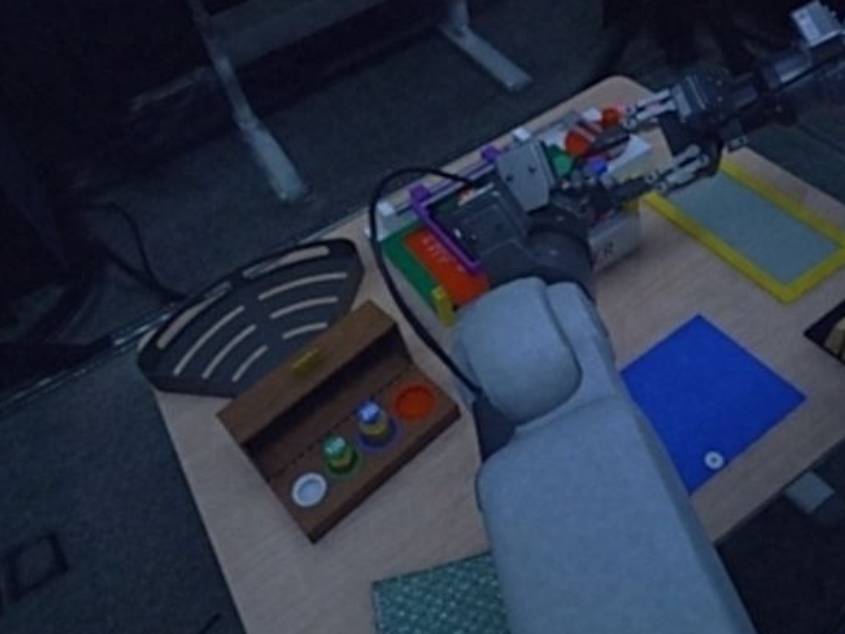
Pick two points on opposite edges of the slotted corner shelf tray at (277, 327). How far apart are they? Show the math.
Real size ≈ 29.5 cm
Opposite edges: (155, 390), (353, 241)
Apparent size = sqrt((353 - 155)^2 + (390 - 241)^2) = 248 px
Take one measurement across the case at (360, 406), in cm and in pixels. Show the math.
Real size ≈ 19.4 cm
Opposite edges: (263, 480), (416, 365)
Apparent size = sqrt((416 - 263)^2 + (480 - 365)^2) = 191 px
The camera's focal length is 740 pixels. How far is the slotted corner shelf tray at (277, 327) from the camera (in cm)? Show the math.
Depth = focal length * real size / apparent size = 740 * 29.5 / 248 = 88.0 cm
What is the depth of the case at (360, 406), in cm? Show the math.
Depth = focal length * real size / apparent size = 740 * 19.4 / 191 = 75.2 cm
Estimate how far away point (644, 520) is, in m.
0.33
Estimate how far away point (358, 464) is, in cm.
73.6
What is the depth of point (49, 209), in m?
2.05
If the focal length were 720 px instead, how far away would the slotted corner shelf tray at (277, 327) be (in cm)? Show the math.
Depth = focal length * real size / apparent size = 720 * 29.5 / 248 = 85.6 cm
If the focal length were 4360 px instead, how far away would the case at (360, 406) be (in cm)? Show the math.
Depth = focal length * real size / apparent size = 4360 * 19.4 / 191 = 442.8 cm
